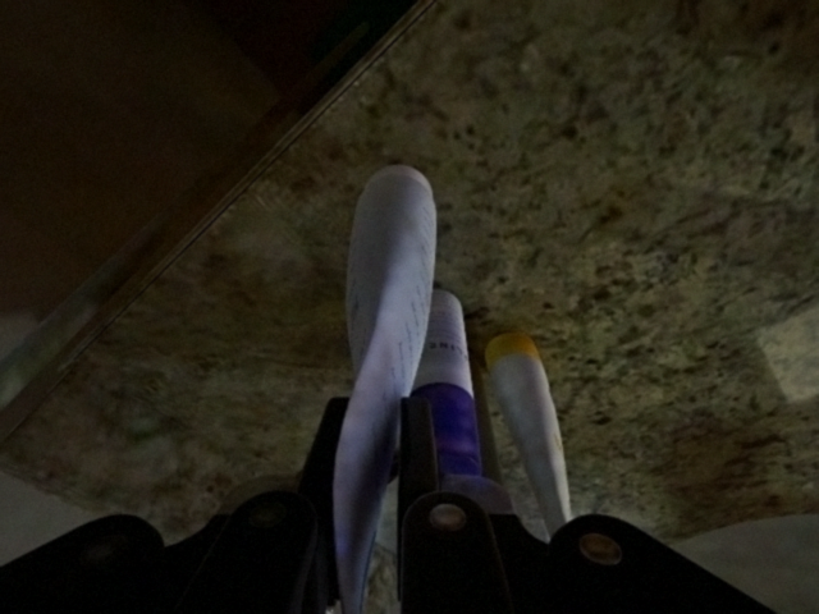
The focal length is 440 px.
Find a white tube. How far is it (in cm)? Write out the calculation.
Pixel: (512, 394)
Edges: (513, 439), (557, 425)
Apparent size = √((557 - 513)² + (439 - 425)²) = 46 px
Physical size ≈ 2.5 cm
Distance from the camera = focal length × physical size / apparent size = 440 × 2.5 / 46 = 23.9 cm
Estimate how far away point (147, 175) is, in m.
0.513
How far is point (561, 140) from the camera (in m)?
0.224
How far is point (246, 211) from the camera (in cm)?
25.1
